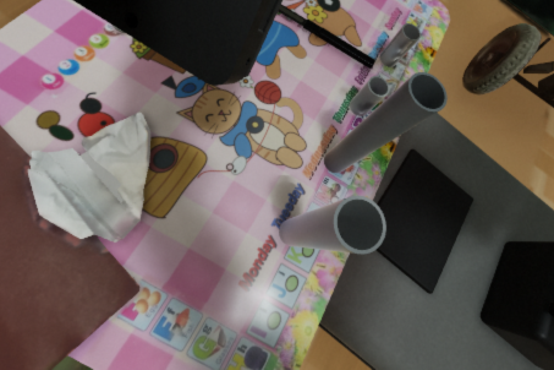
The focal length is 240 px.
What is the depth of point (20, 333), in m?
0.179
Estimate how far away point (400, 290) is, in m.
0.375
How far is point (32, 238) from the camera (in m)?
0.195
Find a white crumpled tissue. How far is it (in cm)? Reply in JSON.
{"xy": [71, 196], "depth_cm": 20.1}
